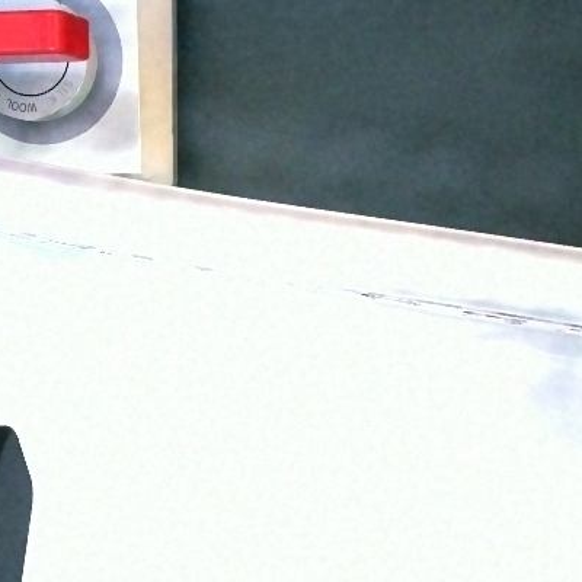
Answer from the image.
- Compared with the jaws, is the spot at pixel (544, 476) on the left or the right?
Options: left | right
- right
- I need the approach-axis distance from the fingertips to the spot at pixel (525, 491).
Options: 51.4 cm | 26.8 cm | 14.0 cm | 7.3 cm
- 14.0 cm
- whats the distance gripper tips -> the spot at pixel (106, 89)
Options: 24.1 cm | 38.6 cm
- 24.1 cm
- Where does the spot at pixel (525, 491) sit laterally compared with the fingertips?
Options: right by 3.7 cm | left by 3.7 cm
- right by 3.7 cm
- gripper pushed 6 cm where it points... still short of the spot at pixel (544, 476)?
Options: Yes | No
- Yes
